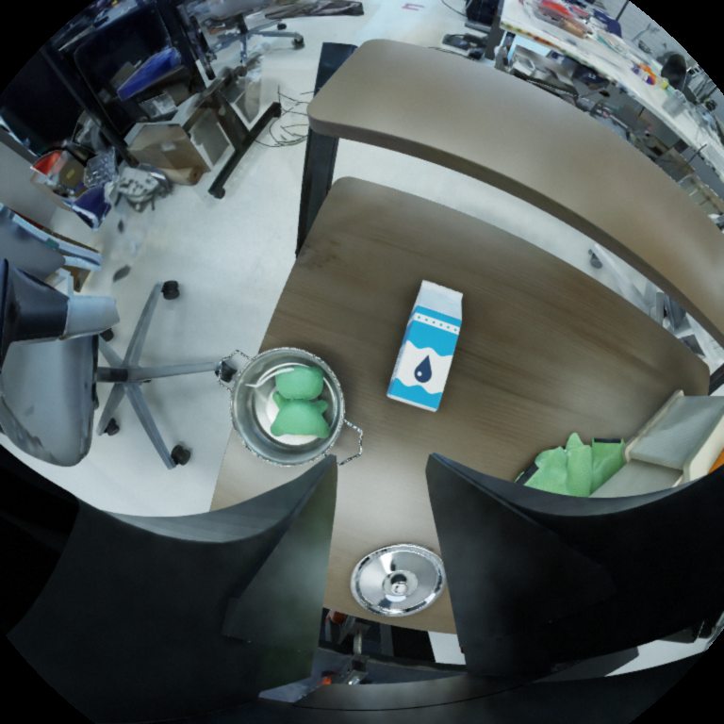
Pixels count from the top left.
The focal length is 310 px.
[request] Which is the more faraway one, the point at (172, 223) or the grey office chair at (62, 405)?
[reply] the point at (172, 223)
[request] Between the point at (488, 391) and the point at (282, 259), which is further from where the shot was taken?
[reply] the point at (282, 259)
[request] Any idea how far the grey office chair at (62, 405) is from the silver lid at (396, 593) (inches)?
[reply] ~30.2 inches
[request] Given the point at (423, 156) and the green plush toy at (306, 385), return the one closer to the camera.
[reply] the point at (423, 156)
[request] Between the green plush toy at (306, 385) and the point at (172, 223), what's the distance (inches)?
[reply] ~49.1 inches
